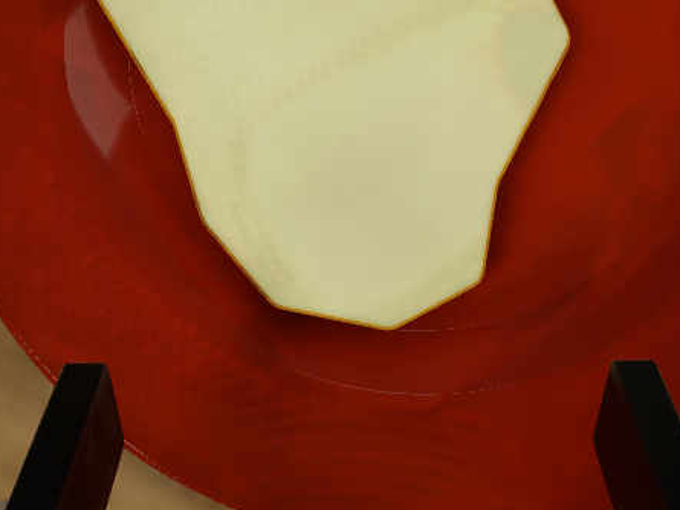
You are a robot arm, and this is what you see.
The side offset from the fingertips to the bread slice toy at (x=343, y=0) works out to 3 mm left.
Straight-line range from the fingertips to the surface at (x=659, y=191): 101 mm.
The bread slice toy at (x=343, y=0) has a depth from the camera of 192 mm.
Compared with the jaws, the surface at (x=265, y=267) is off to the left.
